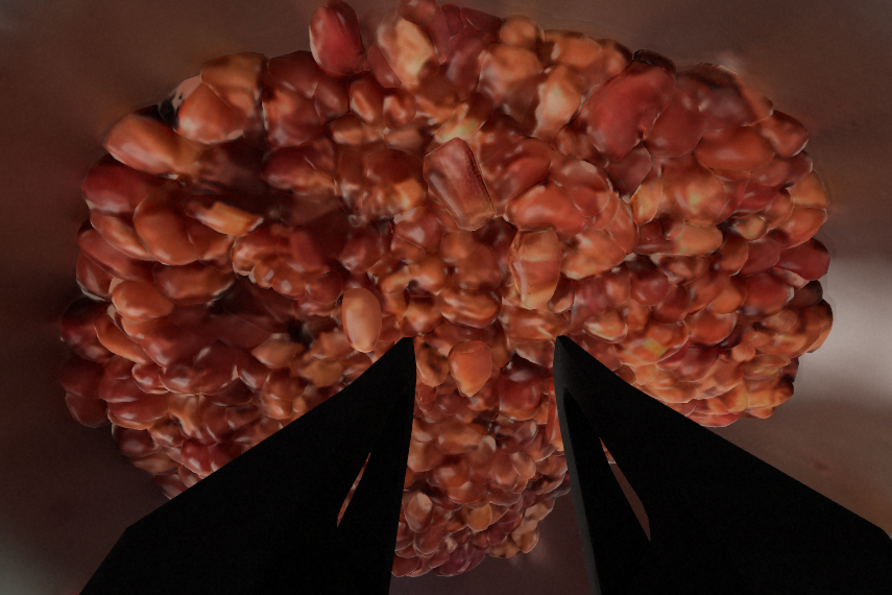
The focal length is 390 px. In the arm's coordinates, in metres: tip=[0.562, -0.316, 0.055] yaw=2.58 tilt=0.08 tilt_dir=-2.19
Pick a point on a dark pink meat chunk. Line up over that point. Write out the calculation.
Dark pink meat chunk: pixel (450, 169)
Spot straight below the gripper: (480, 257)
Offset right in the picture ≈ -0.011 m
Offset up in the picture ≈ 0.042 m
Picture right, in the arm's axes = (cos(yaw), sin(yaw)) = (cos(2.58), sin(2.58)) = (-0.846, 0.533)
Picture up, in the arm's axes = (-sin(yaw), cos(yaw)) = (-0.533, -0.846)
Move = offset right × picture right + offset up × picture up = -0.011 × (-0.846, 0.533) + 0.042 × (-0.533, -0.846) = (-0.013, -0.041) m
New position = tip + move = (0.562, -0.316) + (-0.013, -0.041) = (0.549, -0.357) m
Distance to move = √((-0.013)² + (-0.041)²) = 0.043 m
Lined up before moving (within 0.02 m)? 0.043 ≥ 0.02, so no
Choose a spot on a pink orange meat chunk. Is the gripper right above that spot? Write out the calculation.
Pink orange meat chunk: pixel (541, 259)
Spot straight below the gripper: (480, 257)
Offset right in the picture ≈ 0.026 m
Offset up in the picture ≈ 0.005 m
Picture right, in the arm's axes = (cos(yaw), sin(yaw)) = (cos(2.58), sin(2.58)) = (-0.846, 0.533)
Picture up, in the arm's axes = (-sin(yaw), cos(yaw)) = (-0.533, -0.846)
Move = offset right × picture right + offset up × picture up = 0.026 × (-0.846, 0.533) + 0.005 × (-0.533, -0.846) = (-0.025, 0.010) m
New position = tip + move = (0.562, -0.316) + (-0.025, 0.010) = (0.537, -0.306) m
Distance to move = √((-0.025)² + 0.010²) = 0.027 m
Lined up (within 0.02 m)? 0.027 ≥ 0.02, so no
